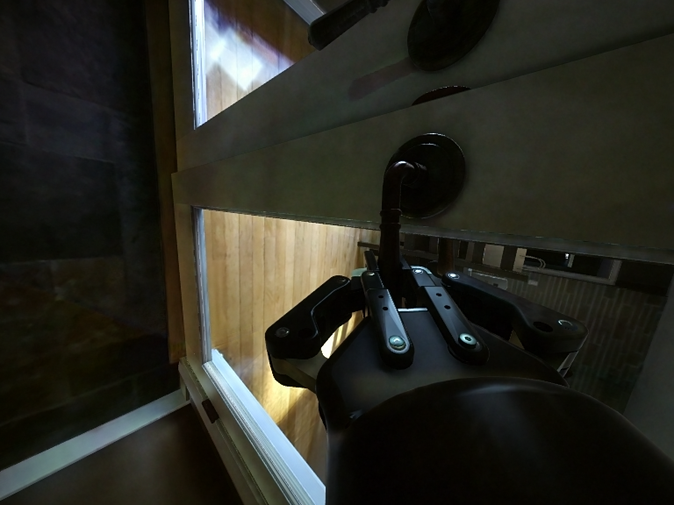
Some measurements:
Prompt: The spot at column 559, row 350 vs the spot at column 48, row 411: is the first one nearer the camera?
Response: yes

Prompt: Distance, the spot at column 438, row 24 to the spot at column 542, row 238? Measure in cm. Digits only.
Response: 18.4

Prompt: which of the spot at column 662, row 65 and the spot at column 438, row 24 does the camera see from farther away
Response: spot at column 438, row 24

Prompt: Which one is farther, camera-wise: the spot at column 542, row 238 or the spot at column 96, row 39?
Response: spot at column 96, row 39

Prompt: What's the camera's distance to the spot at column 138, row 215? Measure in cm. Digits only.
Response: 73.8

